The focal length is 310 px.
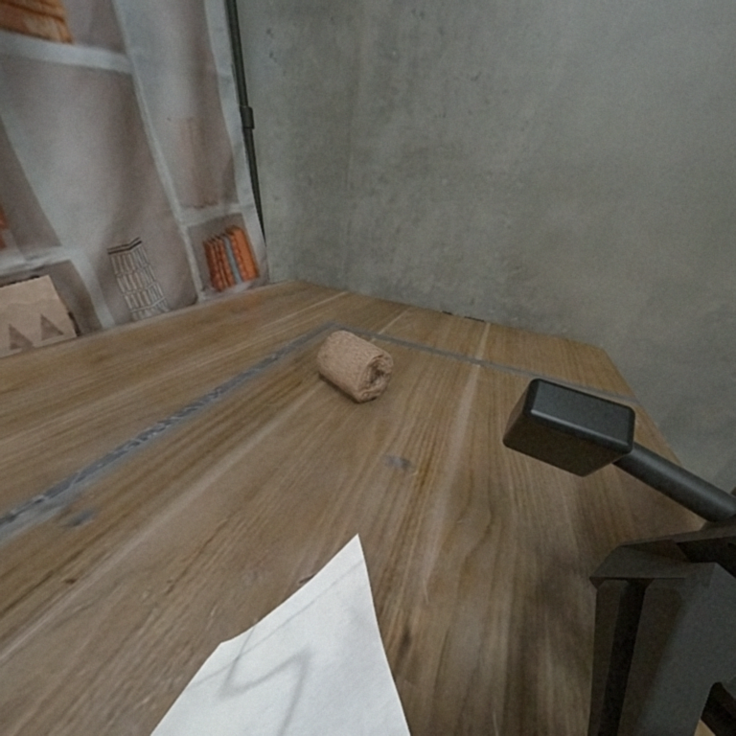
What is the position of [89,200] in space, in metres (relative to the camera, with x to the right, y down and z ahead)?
(-0.381, -0.229, 0.419)

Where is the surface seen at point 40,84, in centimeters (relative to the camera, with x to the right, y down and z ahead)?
(-38.2, -33.0, 35.7)

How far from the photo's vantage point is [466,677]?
0.512 ft

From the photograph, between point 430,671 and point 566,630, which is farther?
point 566,630

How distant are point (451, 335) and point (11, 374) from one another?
1.981 feet

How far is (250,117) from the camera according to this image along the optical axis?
62.6 centimetres

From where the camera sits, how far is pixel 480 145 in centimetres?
55.5

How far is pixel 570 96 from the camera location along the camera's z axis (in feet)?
1.60

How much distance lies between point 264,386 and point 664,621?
0.35 meters

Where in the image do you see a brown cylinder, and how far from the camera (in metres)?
(342, 361), 0.339 metres

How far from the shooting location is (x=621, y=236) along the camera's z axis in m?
0.53

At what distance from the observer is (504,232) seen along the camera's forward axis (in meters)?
0.59

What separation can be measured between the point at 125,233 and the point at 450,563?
0.61 m

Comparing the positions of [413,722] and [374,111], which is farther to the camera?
[374,111]

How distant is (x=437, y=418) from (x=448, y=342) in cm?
23.2

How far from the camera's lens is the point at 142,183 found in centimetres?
48.3

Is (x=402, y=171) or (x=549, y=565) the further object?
(x=402, y=171)

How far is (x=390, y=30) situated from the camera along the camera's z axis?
1.777 feet
